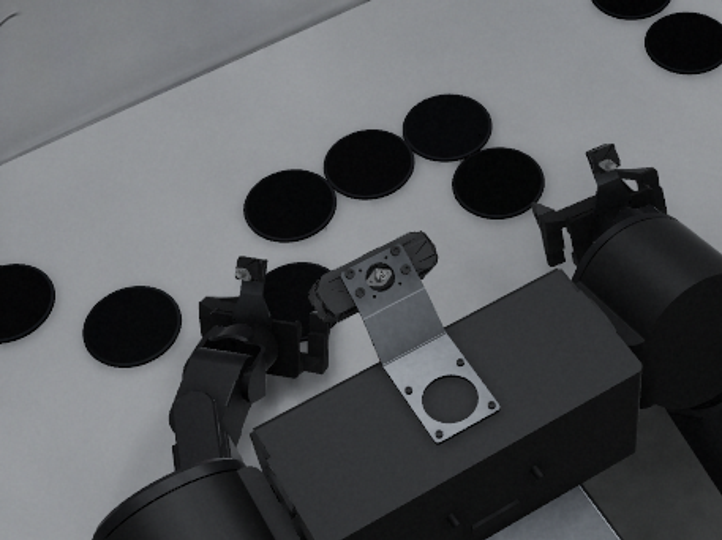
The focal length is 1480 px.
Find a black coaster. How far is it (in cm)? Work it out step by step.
Location: (506, 195)
Edges: (451, 183), (545, 183)
Size in the image = 545 − 451 = 94 px
Real size ≈ 11.3 cm
Distance = focal length × real size / size in the image = 1480 × 11.3 / 94 = 177.9 cm
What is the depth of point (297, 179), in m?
1.813
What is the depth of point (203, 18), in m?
1.889
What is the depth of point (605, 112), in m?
1.866
